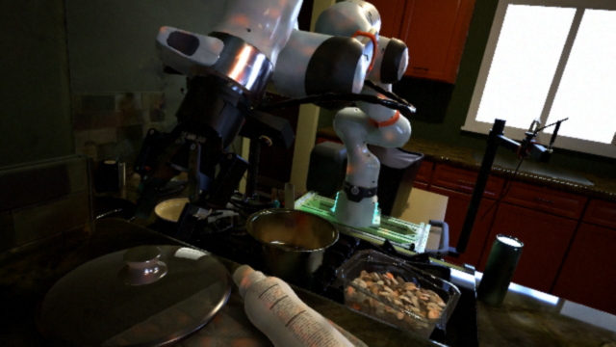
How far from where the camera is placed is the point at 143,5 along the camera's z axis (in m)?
1.06

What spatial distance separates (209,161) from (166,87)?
981 mm

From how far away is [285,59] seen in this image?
1.491 ft

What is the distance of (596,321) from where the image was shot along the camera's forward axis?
2.502 ft

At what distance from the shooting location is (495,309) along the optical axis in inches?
29.58

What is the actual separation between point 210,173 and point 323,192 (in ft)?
3.63

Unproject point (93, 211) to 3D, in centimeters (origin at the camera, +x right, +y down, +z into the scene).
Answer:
(-31.2, 5.5, 49.6)

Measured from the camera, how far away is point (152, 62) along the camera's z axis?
1.14m

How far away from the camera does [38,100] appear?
403 millimetres

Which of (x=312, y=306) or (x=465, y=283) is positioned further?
(x=465, y=283)

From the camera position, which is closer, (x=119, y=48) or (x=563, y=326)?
(x=563, y=326)

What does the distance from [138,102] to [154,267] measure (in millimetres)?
902

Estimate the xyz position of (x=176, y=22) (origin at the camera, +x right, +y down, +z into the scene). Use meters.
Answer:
(-0.460, -0.528, 1.191)

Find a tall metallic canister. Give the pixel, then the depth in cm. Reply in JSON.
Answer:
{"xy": [503, 273], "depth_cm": 73.4}

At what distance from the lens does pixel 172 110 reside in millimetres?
1274

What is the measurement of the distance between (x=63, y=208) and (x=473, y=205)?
113.2 cm

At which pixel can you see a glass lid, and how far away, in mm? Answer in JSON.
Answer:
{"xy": [134, 297], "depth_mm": 341}

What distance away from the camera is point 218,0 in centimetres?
134.8

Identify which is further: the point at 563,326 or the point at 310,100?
the point at 563,326
